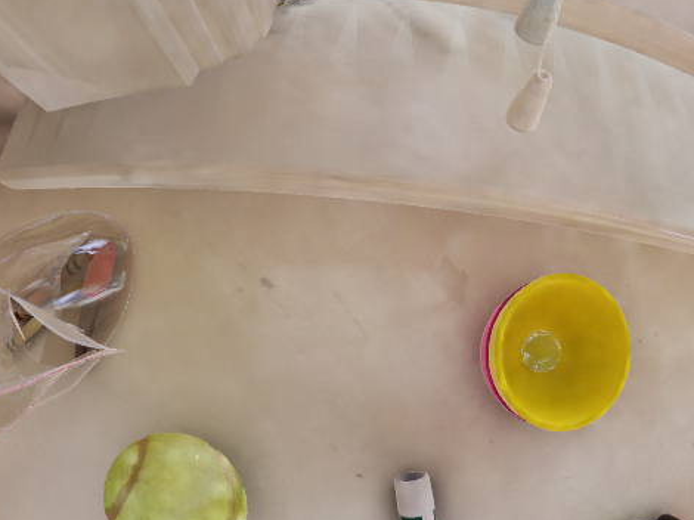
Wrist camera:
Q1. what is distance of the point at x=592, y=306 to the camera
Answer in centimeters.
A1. around 14.1 cm

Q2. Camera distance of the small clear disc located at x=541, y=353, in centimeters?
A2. around 14.9 cm

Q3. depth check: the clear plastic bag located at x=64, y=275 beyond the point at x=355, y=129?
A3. yes

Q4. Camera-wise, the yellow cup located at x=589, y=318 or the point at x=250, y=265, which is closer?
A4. the yellow cup located at x=589, y=318

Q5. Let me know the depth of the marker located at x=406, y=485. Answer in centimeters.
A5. around 14.7 cm

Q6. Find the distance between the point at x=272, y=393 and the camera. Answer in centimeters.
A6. around 17.5 cm

